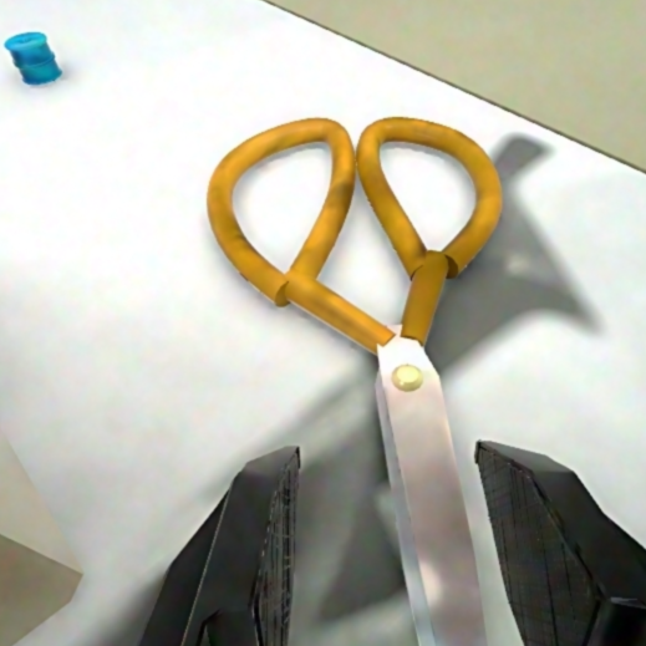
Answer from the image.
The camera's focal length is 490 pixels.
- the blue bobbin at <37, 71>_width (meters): 0.019
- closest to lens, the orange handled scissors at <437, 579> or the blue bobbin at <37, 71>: orange handled scissors
